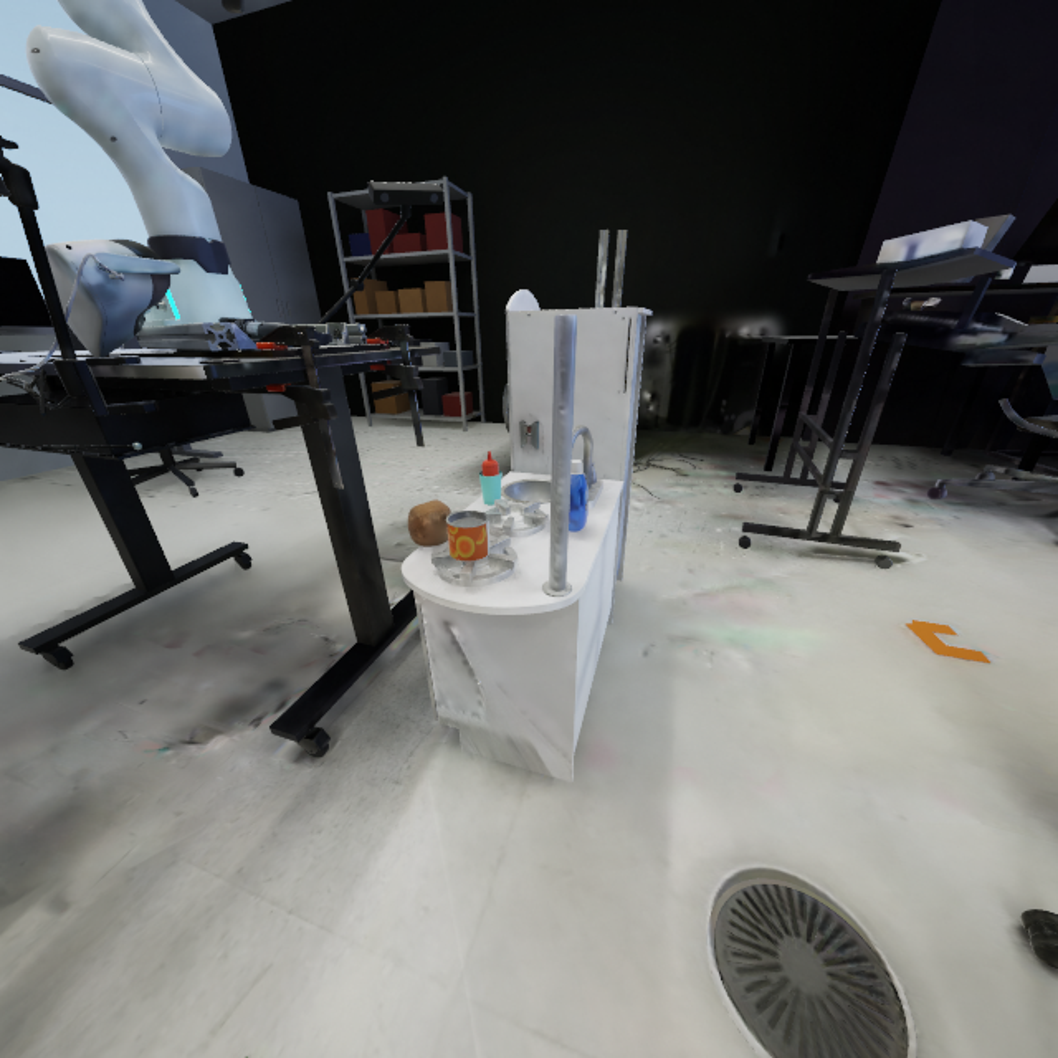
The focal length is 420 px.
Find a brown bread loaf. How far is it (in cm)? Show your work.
Location: (433, 513)
Edge pixels: (429, 501), (429, 547)
Size in the image = 547 - 501 = 46 px
True size ~ 8.0 cm
Depth = focal length * true size / size in the image = 420 * 8.0 / 46 = 73.0 cm
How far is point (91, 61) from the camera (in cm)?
60.6
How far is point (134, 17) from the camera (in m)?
0.648
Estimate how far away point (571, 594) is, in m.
0.597
